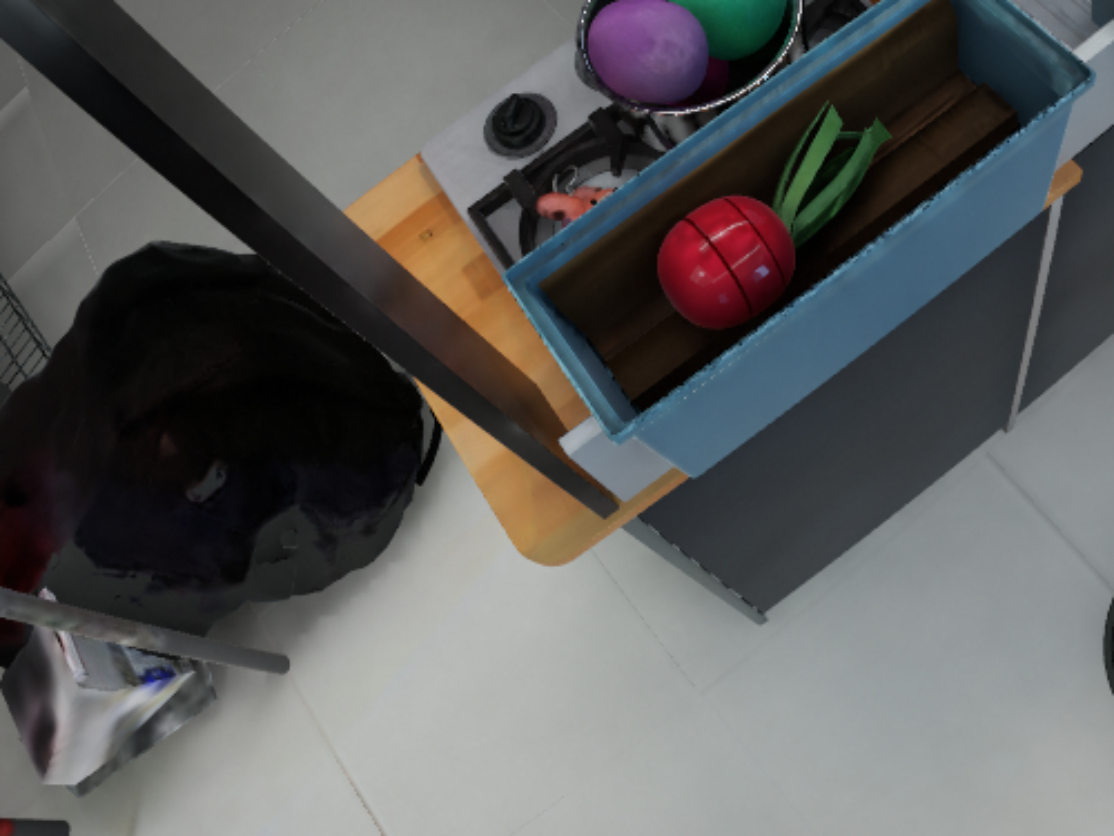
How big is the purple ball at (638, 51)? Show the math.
True size ≈ 6.5 cm
Opposite edges: (588, 51), (707, 51)
Apparent size = 707 - 588 = 119 px
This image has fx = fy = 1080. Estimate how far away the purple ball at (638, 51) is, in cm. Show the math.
Distance = focal length * true size / apparent size = 1080 * 6.5 / 119 = 59.0 cm
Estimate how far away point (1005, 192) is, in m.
0.49
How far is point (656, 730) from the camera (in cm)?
108.8
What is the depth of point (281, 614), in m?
1.25
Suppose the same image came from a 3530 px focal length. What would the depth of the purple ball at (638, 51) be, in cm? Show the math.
Distance = focal length * true size / apparent size = 3530 * 6.5 / 119 = 192.8 cm
